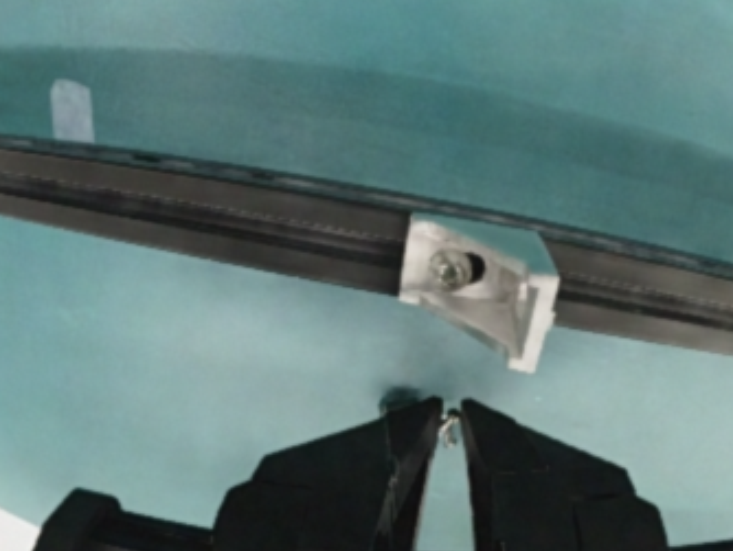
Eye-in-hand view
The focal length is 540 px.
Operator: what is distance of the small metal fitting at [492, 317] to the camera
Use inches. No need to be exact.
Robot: 4
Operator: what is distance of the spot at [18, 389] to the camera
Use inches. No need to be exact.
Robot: 8
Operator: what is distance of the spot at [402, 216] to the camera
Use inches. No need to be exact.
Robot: 4
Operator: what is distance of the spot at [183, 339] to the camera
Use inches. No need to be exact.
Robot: 7
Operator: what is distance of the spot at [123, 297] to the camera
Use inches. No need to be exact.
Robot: 7
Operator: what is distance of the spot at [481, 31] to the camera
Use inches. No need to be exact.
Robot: 5
